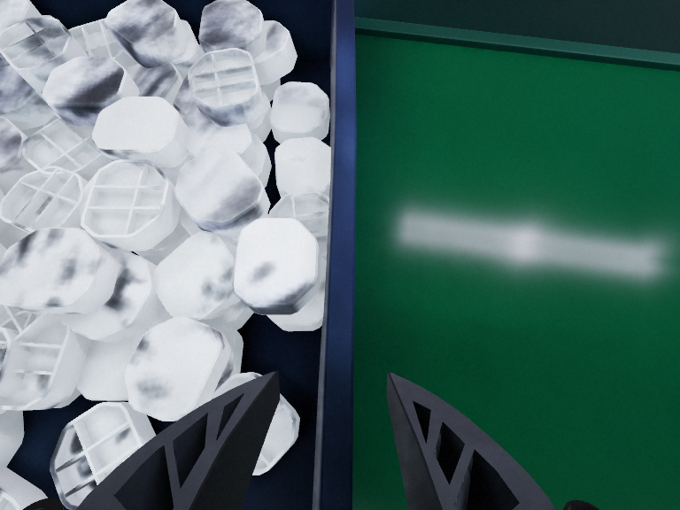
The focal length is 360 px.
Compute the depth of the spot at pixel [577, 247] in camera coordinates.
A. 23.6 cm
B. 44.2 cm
A. 23.6 cm
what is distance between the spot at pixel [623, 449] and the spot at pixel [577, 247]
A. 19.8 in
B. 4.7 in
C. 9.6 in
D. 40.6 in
B. 4.7 in
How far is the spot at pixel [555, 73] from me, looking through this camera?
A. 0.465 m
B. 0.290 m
B. 0.290 m
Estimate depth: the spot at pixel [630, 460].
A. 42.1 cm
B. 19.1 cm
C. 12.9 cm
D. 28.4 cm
B. 19.1 cm
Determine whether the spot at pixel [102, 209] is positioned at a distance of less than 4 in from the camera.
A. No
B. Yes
A. No
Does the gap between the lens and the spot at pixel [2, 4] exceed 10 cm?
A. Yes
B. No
A. Yes
